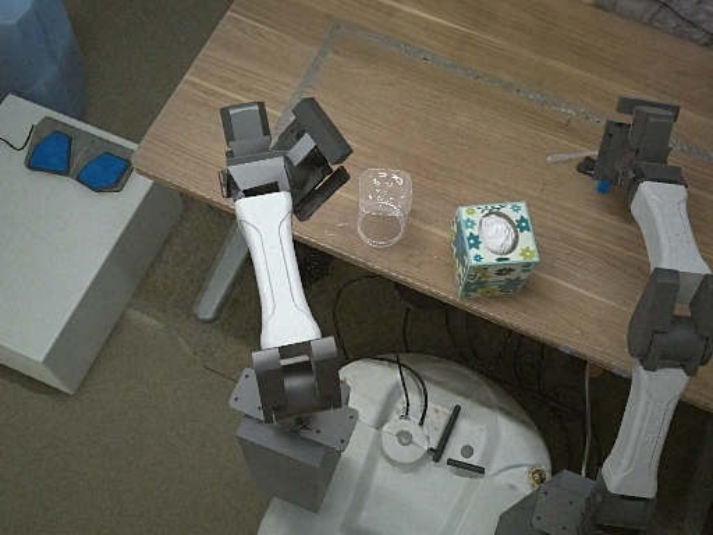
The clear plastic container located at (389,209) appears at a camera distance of 1.33 m.
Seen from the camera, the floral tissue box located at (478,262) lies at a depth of 1.29 m.
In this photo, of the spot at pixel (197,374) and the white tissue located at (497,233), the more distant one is the spot at pixel (197,374).
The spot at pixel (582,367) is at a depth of 2.23 m.
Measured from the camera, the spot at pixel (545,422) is 2.20 m away.
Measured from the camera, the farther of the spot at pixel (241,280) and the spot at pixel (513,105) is the spot at pixel (241,280).
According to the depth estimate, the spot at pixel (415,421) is 1.79 m from the camera.
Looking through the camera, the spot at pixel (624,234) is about 1.47 m away.
